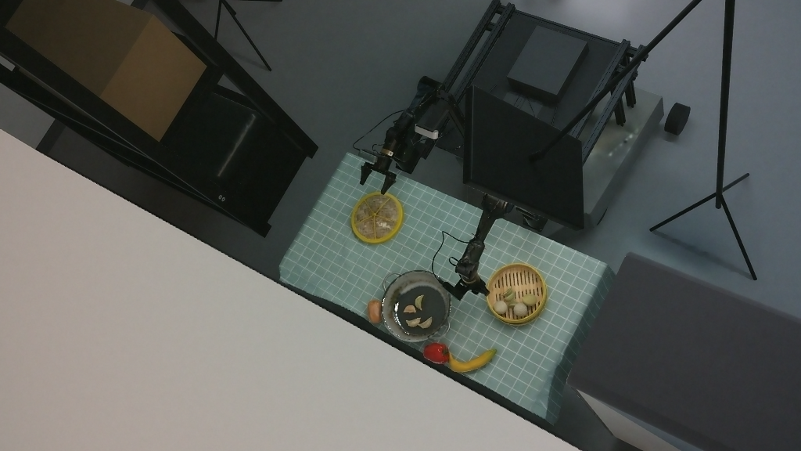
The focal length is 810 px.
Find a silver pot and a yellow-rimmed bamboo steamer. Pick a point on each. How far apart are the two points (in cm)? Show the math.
Silver pot: at (392, 319), depth ~ 310.1 cm
Yellow-rimmed bamboo steamer: at (536, 273), depth ~ 297.2 cm
Difference in the image plane ~ 55.9 cm
Depth difference = 310.1 - 297.2 = 12.9 cm
Distance = sqrt(difference in the image plane**2 + depth difference**2) = sqrt(55.9**2 + 12.9**2) = 57.4 cm
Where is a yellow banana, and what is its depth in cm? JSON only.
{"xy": [463, 366], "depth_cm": 292.7}
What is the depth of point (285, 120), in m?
4.094
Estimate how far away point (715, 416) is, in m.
1.991
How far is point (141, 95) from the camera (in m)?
3.341
